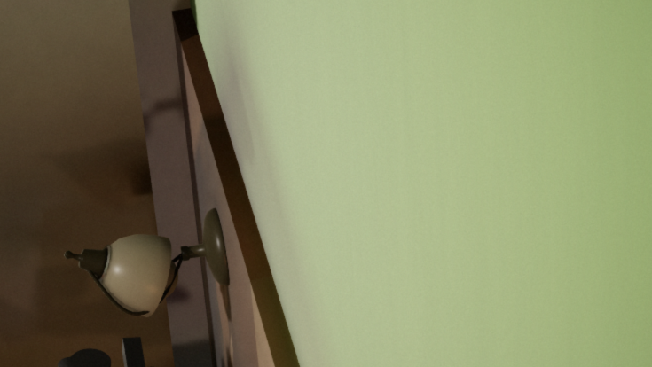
[request] Looking at this photo, what's the depth of the surface at (110, 252)?
[reply] Looks like 3.38 metres.
[request] How far away from the viewer does the white wall lamp shade located at (149, 267) sit?
[reply] 3.36 metres from the camera.
[request] Tell me how far into the scene the wall lamp mount located at (211, 253) sits, measured from the camera.
[reply] Estimated at 3.38 metres.
[request] How much distance separates the camera from the surface at (133, 356)?
[reply] 3.49 metres or so.
[request] How far back from the lens is the surface at (221, 241)?
[reply] Around 3.36 metres.
[request] Judging from the image, how far is the surface at (127, 239) from the wall lamp mount located at (211, 253)?
[reply] Best guess: 0.12 metres.
